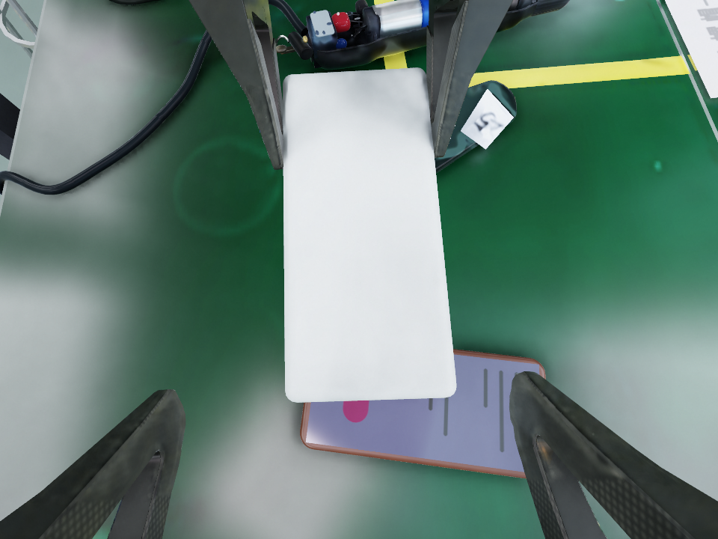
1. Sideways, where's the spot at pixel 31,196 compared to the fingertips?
left 25.1 cm
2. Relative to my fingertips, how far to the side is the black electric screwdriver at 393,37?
right 5.0 cm
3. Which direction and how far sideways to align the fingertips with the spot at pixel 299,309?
left 1.7 cm
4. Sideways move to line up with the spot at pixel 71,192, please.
left 21.8 cm
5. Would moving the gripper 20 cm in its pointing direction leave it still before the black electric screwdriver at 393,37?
yes
